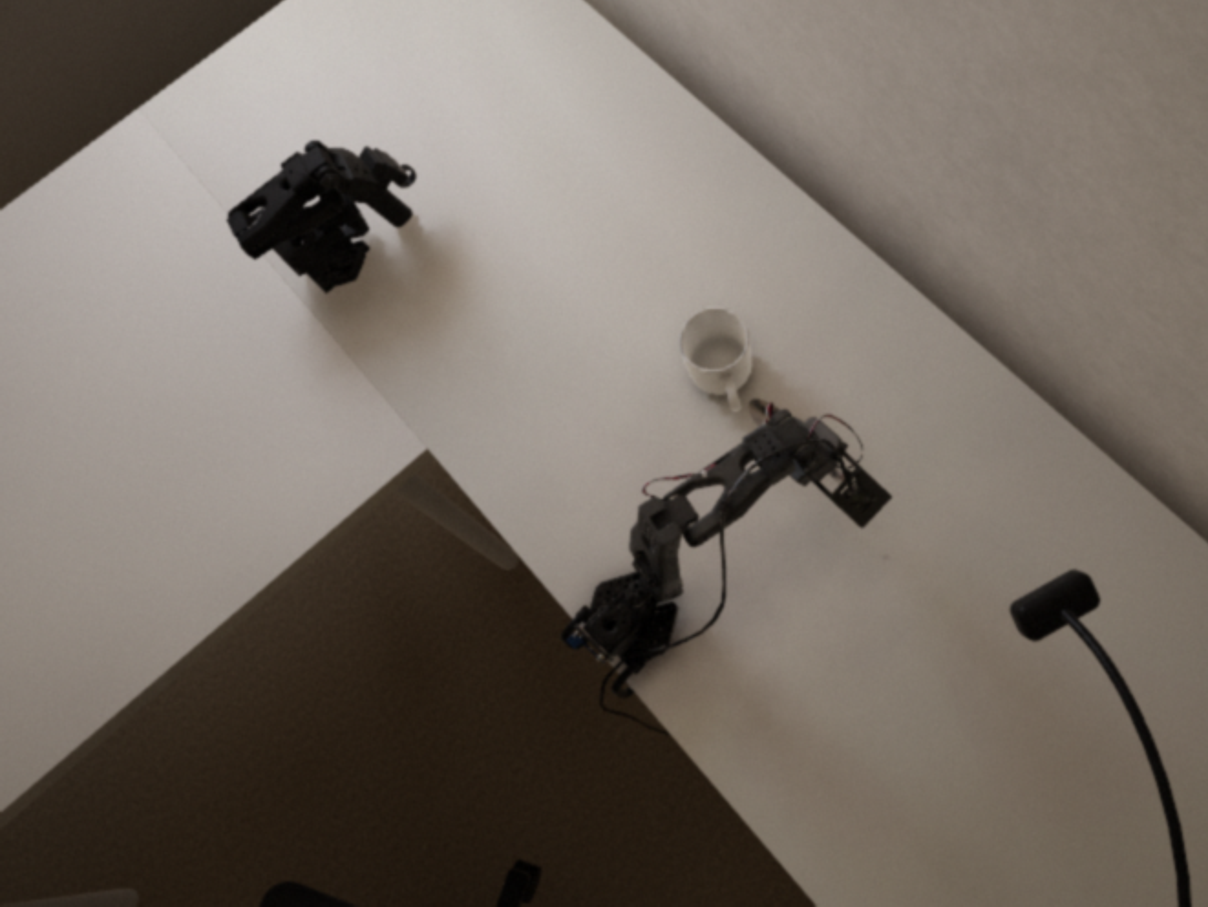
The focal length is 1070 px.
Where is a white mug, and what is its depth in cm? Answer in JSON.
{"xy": [722, 342], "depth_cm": 138.2}
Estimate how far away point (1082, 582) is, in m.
0.792
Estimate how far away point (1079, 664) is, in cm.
120.5
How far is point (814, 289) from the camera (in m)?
1.404
